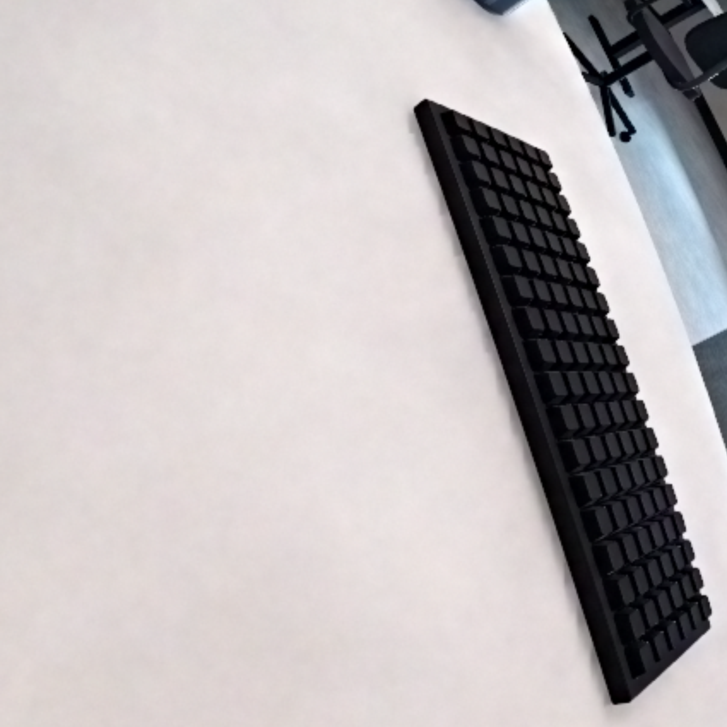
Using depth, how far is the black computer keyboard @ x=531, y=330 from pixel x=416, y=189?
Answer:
10.1 centimeters.
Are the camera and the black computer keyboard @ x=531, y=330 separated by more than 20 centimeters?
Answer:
Yes.
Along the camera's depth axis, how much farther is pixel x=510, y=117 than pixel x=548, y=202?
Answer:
7.0 centimeters.
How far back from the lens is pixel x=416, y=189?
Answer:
38.7 centimeters.
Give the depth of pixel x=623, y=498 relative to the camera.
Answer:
37.2 centimeters.
